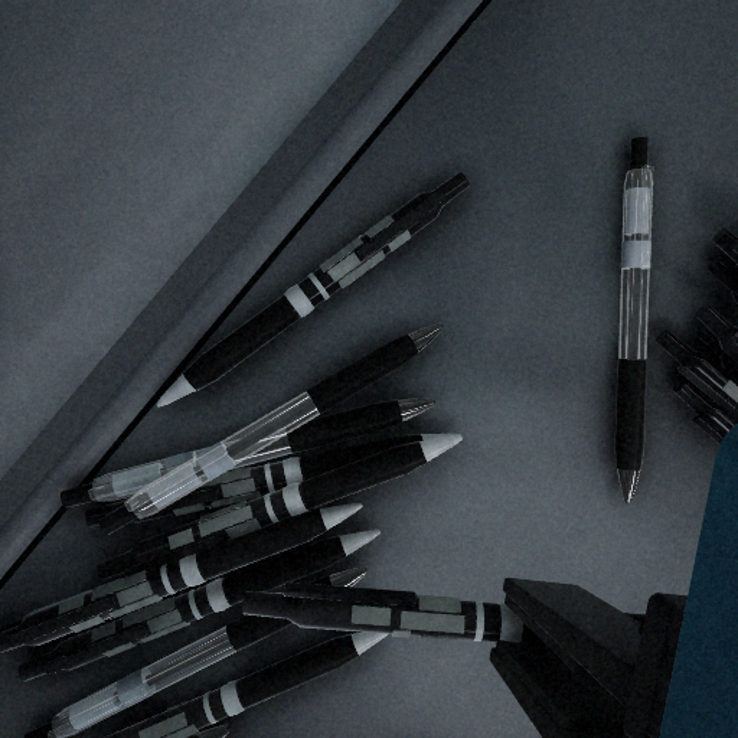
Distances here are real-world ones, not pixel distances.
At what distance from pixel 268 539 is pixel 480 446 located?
0.291 feet

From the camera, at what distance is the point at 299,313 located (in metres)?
0.250

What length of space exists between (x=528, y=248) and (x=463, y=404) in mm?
66

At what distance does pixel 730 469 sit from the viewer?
10.5cm

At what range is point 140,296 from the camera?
0.237 metres

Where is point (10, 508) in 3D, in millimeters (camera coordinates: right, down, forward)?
(-134, 52, 255)

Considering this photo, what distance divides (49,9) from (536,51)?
214 mm

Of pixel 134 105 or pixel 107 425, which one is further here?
pixel 107 425

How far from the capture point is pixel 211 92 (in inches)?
6.28

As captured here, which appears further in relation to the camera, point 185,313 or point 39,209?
point 185,313

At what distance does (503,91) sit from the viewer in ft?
0.856

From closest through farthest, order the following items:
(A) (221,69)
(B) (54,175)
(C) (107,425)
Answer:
1. (B) (54,175)
2. (A) (221,69)
3. (C) (107,425)

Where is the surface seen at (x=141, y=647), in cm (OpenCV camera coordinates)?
(-8.7, 10.7, 26.1)

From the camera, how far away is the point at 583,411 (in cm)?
27.0

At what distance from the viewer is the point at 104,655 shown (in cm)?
25.1

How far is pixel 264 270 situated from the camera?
25.7 centimetres

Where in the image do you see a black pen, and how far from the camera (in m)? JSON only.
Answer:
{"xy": [167, 616], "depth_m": 0.251}

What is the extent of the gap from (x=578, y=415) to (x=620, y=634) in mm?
123
